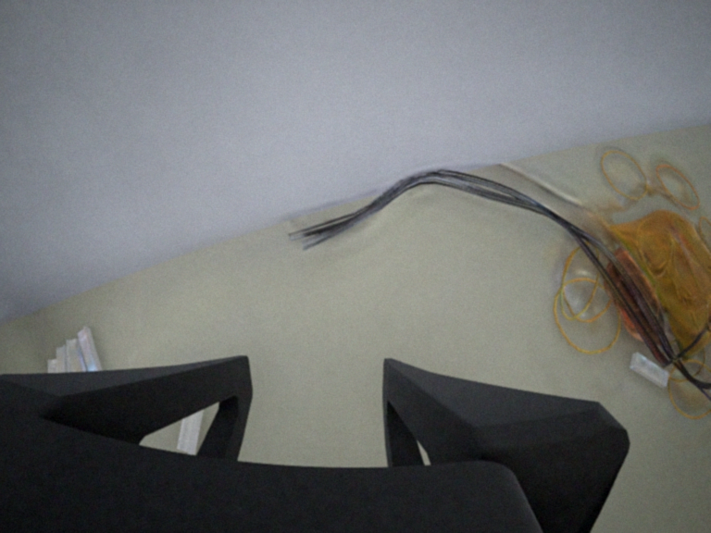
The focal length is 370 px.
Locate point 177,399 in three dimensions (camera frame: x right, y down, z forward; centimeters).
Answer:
(-3.4, 2.5, 6.1)

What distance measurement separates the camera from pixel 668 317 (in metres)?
0.156

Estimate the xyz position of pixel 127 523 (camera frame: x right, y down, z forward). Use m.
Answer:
(-0.019, 0.021, 0.021)

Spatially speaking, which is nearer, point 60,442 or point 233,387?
point 60,442

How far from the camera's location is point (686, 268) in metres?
0.151

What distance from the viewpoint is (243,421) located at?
0.097 m

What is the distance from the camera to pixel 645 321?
0.495ft

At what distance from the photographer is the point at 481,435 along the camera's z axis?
0.103 feet

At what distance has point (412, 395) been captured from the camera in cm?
6.1

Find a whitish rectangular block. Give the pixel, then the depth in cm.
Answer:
[650, 369], 14.4 cm

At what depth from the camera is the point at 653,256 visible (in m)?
0.162

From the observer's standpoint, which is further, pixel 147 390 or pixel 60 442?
pixel 147 390

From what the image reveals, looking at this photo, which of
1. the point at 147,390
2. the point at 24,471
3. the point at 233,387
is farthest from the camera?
the point at 233,387

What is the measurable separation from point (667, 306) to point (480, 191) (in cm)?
13.3

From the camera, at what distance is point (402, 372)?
74 mm

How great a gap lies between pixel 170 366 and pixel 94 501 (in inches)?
1.98

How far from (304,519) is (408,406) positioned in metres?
0.043

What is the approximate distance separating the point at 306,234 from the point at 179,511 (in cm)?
15.9
